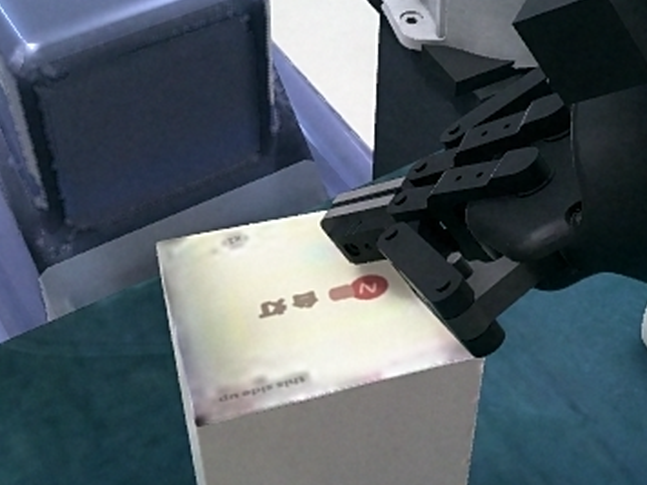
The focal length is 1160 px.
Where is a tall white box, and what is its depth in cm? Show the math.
Pixel: (277, 387)
Edges: (192, 455), (477, 403)
Span in the image = sqrt((477 - 192)^2 + (455 - 403)^2) = 290 px
Actual span: about 10.7 cm
Distance from the camera = focal length * actual span / span in the image = 1160 * 10.7 / 290 = 42.8 cm
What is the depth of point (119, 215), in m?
0.92
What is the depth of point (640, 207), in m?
0.30
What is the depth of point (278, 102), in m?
0.98
